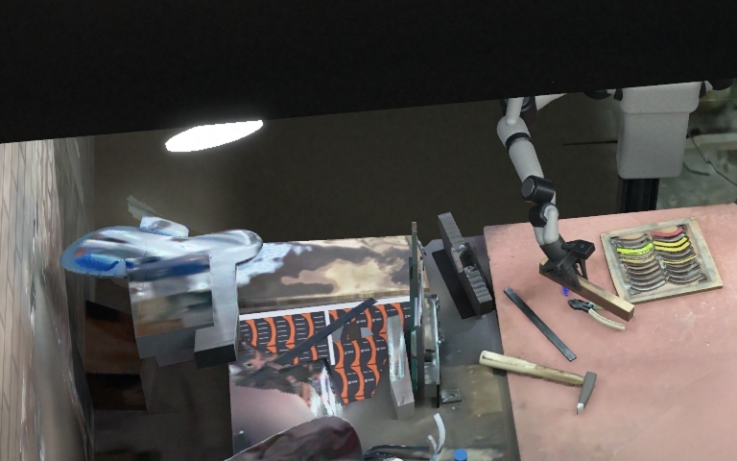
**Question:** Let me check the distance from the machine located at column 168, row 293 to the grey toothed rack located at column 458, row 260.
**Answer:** I get 71 cm.

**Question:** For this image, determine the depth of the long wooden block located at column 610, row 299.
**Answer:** 461 cm or so.

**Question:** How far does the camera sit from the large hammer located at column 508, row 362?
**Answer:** The depth is 461 cm.

